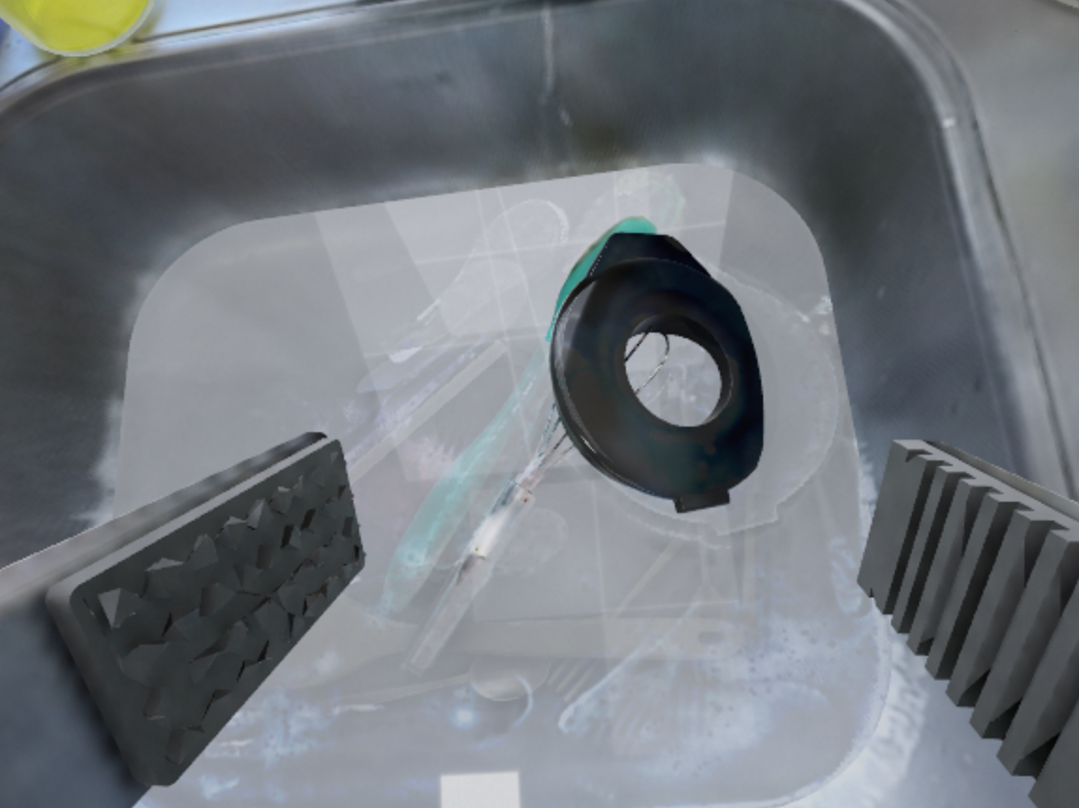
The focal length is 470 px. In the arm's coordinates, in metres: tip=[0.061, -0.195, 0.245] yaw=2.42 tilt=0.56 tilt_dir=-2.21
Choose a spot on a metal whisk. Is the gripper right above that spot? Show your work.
Metal whisk: at (502, 506)
Spot straight below the gripper: (626, 540)
Error right in the image ≈ -0.062 m
Error up in the image ≈ 0.016 m
Image right, in the arm's axes = (cos(yaw), sin(yaw)) = (cos(2.42), sin(2.42)) = (-0.751, 0.661)
Image up, in the arm's axes = (-sin(yaw), cos(yaw)) = (-0.661, -0.751)
Move = error right * image right + error up * image up = -0.062 * (-0.751, 0.661) + 0.016 * (-0.661, -0.751) = (0.036, -0.053) m
New position = tip + move = (0.061, -0.195) + (0.036, -0.053) = (0.097, -0.248) m
Length of the move = sqrt(0.036^2 + (-0.053)^2) = 0.064 m
Lined up (within 0.02 m)? 0.064 >= 0.02, so no
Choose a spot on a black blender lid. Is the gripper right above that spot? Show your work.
Black blender lid: at (677, 461)
Spot straight below the gripper: (626, 540)
Error right in the image ≈ 0.023 m
Error up in the image ≈ 0.036 m
Image right, in the arm's axes = (cos(yaw), sin(yaw)) = (cos(2.42), sin(2.42)) = (-0.751, 0.661)
Image up, in the arm's axes = (-sin(yaw), cos(yaw)) = (-0.661, -0.751)
Move = error right * image right + error up * image up = 0.023 * (-0.751, 0.661) + 0.036 * (-0.661, -0.751) = (-0.041, -0.012) m
New position = tip + move = (0.061, -0.195) + (-0.041, -0.012) = (0.020, -0.207) m
Length of the move = sqrt((-0.041)^2 + (-0.012)^2) = 0.043 m
Lined up (within 0.02 m)? 0.043 >= 0.02, so no
